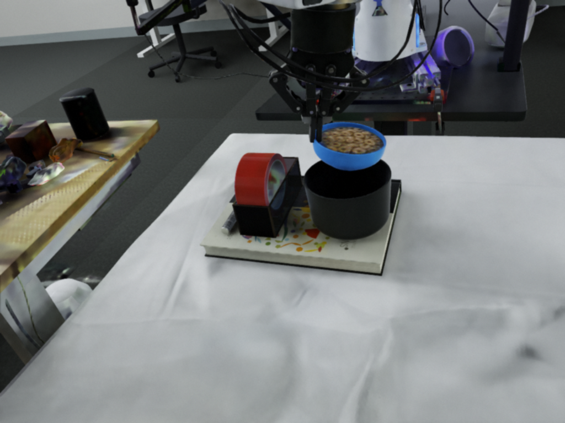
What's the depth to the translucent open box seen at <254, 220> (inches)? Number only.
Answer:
27.9
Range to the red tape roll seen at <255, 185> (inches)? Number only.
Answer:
26.7
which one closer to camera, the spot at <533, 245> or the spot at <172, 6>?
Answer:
spot at <533, 245>
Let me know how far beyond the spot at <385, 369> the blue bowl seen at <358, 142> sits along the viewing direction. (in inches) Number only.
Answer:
4.4
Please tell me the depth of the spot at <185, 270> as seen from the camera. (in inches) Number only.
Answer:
28.8
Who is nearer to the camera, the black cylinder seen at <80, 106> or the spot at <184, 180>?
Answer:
black cylinder seen at <80, 106>
